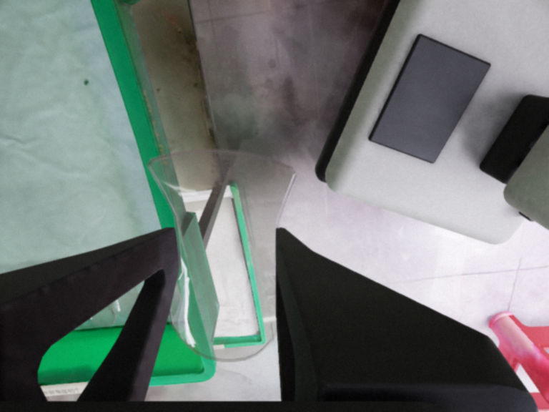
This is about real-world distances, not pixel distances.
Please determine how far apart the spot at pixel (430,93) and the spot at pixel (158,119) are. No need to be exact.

Around 51 centimeters, point to point.

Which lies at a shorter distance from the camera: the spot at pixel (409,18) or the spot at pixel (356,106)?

The spot at pixel (409,18) is closer.

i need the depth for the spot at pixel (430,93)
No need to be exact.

61 centimeters, roughly.

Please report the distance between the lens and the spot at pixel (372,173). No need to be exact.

Maybe 68 centimeters.

